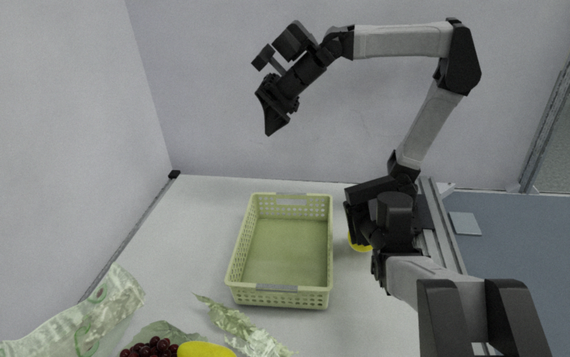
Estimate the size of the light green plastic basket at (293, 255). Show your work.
Physical size ≈ 21.0 cm
Edges: (234, 247), (332, 252)
Size in pixels = √((332 - 234)² + (252 - 247)²) = 98 px
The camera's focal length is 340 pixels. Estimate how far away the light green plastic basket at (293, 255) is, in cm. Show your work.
Depth = focal length · physical size / size in pixels = 340 · 21.0 / 98 = 72.9 cm
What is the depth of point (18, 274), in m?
0.616
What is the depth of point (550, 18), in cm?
76.0
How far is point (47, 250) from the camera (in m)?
0.674
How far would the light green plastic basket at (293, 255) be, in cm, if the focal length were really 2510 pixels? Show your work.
Depth = focal length · physical size / size in pixels = 2510 · 21.0 / 98 = 537.9 cm
